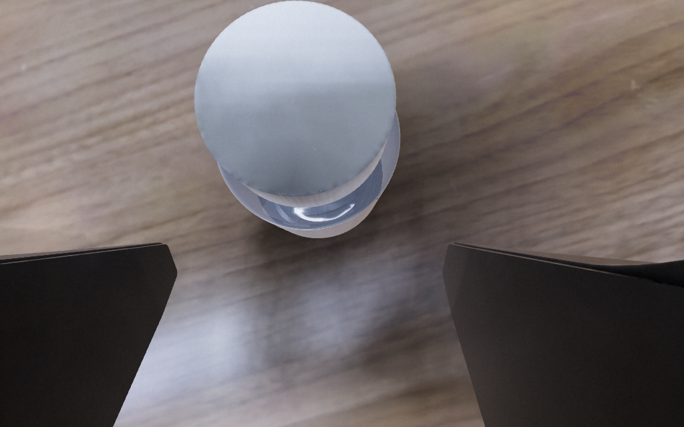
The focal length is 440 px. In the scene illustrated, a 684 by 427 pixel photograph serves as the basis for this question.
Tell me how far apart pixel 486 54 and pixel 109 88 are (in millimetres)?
141

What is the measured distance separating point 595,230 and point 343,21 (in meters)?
0.125

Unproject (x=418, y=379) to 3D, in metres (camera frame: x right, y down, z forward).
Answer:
(0.026, 0.058, 0.153)

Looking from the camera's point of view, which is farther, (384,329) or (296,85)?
(384,329)

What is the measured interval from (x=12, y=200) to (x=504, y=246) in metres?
0.178

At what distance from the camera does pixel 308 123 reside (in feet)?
0.262

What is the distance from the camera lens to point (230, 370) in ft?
0.502

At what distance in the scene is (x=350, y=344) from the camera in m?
0.154

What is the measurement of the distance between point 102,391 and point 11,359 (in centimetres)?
2.7

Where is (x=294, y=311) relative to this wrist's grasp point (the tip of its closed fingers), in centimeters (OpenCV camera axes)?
(-0.8, 2.3, 3.8)

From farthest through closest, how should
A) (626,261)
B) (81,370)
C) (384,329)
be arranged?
(384,329) > (81,370) > (626,261)

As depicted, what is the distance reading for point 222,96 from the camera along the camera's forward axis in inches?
3.16

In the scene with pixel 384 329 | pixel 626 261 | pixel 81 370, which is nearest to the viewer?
pixel 626 261

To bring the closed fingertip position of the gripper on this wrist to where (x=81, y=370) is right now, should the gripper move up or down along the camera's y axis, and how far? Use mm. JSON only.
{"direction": "down", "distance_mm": 17}

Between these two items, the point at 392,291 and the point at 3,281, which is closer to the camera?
the point at 3,281

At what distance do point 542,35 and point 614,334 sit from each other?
149 mm

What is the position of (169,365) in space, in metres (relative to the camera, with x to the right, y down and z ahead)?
(-0.060, 0.053, 0.153)

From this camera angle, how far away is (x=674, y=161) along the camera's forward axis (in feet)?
0.525

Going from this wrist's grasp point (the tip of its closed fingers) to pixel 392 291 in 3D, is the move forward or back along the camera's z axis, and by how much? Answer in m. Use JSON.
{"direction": "forward", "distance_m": 0.039}

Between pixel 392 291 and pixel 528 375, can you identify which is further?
pixel 392 291

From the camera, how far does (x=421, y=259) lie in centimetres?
15.7

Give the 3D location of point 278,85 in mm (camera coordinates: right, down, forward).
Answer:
(-12, -23, 80)

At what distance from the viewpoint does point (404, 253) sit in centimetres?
15.7

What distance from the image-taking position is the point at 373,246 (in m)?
0.157

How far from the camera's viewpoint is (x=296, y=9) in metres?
0.082

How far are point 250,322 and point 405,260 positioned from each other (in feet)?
0.193

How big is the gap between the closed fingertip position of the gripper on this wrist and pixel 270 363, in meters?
0.057
